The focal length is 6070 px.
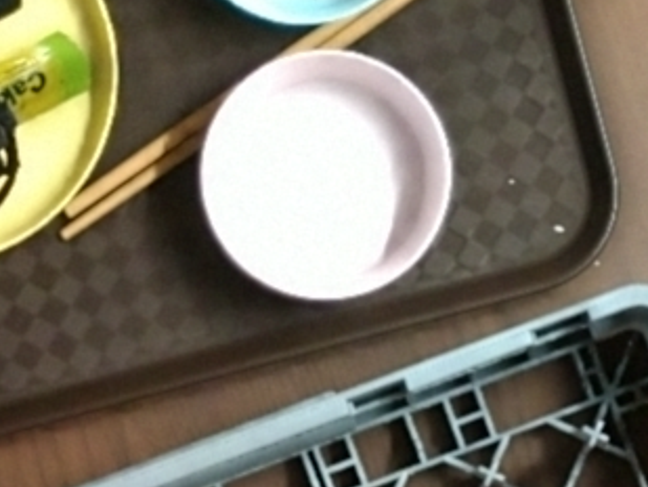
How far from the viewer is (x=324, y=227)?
2958 millimetres

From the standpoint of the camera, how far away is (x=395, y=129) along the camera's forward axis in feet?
9.710

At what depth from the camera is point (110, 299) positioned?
2960 mm

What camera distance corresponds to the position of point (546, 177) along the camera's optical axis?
2961 mm

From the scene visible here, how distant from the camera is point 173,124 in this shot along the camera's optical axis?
296.4 centimetres

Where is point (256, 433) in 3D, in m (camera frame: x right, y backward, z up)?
(-0.032, -2.858, -0.089)

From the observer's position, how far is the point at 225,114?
9.586 ft

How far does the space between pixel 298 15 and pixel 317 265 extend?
123mm

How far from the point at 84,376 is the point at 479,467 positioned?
21.5 cm

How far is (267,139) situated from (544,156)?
0.444 ft

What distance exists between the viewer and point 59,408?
9.659ft

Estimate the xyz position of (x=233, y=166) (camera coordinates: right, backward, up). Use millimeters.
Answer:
(-44, -2957, 37)

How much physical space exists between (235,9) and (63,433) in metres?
0.223

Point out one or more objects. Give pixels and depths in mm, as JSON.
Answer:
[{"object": "pink bowl", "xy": [330, 194], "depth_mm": 2959}]

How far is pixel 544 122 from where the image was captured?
9.718 ft
